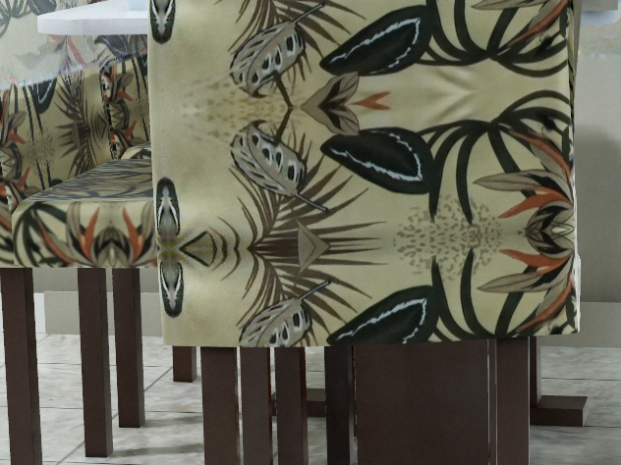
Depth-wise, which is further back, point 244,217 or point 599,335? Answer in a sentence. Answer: Point 599,335 is more distant.
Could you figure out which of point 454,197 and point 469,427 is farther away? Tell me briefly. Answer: Farther: point 469,427
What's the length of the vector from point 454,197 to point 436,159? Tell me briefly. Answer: 0.05 metres
